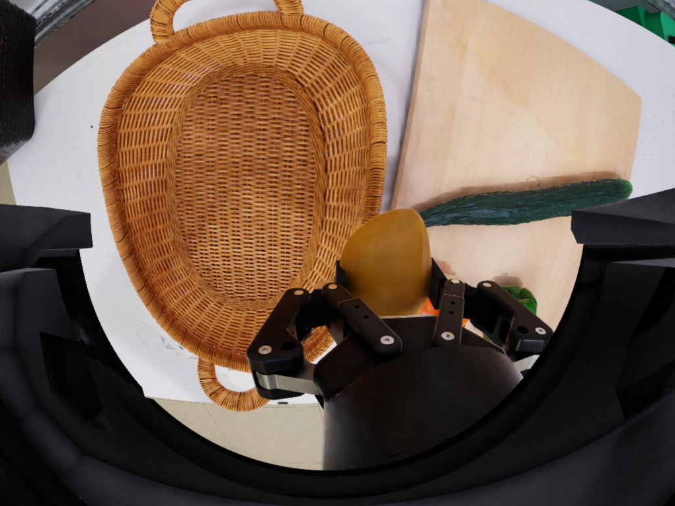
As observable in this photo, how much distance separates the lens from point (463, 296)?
14.7cm

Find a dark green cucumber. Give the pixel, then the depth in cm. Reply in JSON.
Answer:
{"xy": [603, 193], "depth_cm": 24.2}

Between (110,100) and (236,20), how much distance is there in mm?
130

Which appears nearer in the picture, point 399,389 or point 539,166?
point 399,389

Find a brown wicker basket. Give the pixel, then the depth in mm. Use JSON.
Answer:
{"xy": [256, 211], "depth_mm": 317}

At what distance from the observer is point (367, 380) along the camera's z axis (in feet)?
0.253

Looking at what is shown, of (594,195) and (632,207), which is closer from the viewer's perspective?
(632,207)

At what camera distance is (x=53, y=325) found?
1.1 centimetres

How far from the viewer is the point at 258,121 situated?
0.273m

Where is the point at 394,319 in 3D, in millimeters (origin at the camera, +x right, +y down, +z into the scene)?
(27, 31, 135)

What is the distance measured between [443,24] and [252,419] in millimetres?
1618

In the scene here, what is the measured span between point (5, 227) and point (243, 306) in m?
0.367

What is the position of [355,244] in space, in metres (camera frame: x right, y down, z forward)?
(0.011, -0.005, 0.176)

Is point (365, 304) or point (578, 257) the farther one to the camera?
point (578, 257)

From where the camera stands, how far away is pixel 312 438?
134.7 centimetres

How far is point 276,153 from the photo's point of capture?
291mm

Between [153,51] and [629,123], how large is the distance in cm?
56.8

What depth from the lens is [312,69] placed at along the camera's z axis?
9.60 inches

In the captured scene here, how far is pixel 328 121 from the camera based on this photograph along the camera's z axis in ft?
0.891
